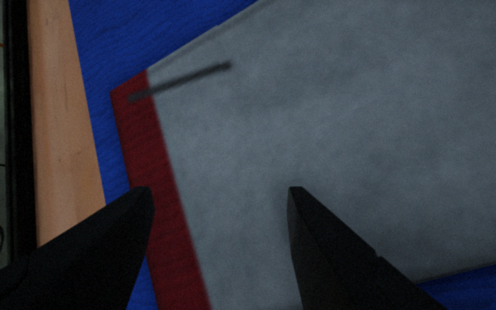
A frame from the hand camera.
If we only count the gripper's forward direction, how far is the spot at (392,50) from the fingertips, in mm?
61 millimeters.

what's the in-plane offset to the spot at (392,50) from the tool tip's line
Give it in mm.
74 millimeters to the right, 37 millimeters up.

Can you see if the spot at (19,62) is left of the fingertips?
Yes.

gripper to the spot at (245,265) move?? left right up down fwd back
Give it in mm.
8 millimeters to the right, 55 millimeters down, 22 millimeters forward.

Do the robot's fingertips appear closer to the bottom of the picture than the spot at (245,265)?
No.

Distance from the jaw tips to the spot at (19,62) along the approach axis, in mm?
311 millimeters.

